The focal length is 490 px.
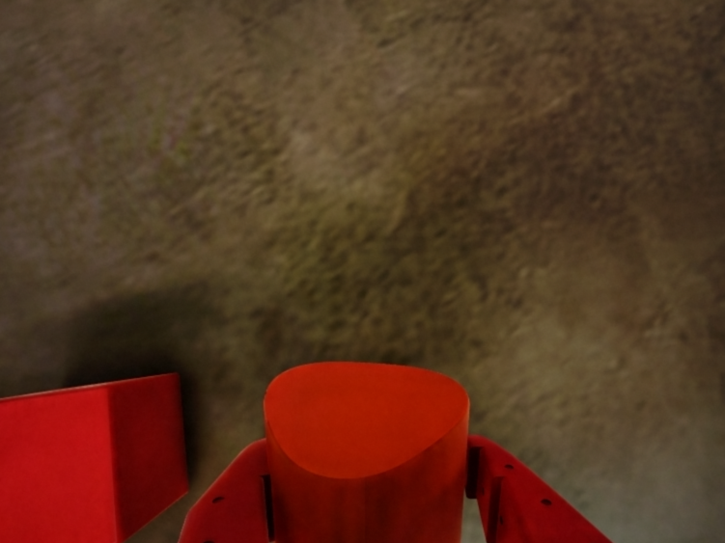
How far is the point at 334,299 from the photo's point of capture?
15.3cm

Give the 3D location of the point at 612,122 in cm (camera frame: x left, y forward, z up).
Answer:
(-8.0, 15.6, 4.8)

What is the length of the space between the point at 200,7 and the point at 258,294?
101 mm

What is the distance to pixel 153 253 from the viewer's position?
159 millimetres

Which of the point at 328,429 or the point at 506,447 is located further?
the point at 506,447

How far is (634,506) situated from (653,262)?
72 mm

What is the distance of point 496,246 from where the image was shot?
15.3 centimetres

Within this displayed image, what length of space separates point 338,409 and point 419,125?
10.5 cm

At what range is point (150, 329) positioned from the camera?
156 mm

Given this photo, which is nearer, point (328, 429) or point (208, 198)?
point (328, 429)

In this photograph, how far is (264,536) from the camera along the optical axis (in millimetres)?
71

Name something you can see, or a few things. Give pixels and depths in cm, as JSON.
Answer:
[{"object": "red cube", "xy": [30, 494], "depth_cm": 11.3}, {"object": "orange rounded triangle block", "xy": [382, 463], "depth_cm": 7.2}]

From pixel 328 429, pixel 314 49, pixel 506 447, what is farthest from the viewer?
pixel 314 49

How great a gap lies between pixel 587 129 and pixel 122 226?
15.2cm

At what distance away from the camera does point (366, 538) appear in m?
0.072

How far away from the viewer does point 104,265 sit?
0.159m

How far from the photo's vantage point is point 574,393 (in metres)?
0.145

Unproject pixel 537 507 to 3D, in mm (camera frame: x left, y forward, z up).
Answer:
(-27, 75, -36)
